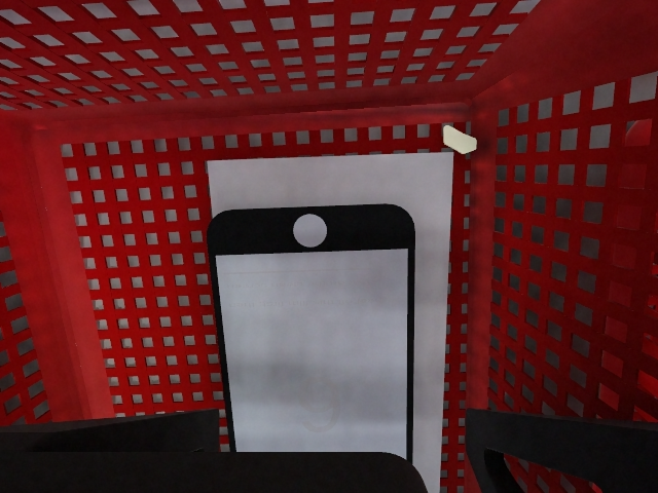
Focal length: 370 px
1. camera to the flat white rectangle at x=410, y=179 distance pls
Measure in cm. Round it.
13 cm.
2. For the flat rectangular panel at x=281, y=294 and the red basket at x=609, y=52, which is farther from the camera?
The flat rectangular panel.
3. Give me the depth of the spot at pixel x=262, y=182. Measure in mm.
126 mm.
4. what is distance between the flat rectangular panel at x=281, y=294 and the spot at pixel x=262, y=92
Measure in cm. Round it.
7 cm.
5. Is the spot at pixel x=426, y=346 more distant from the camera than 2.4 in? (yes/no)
Yes.
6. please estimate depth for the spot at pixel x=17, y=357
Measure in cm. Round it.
12 cm.
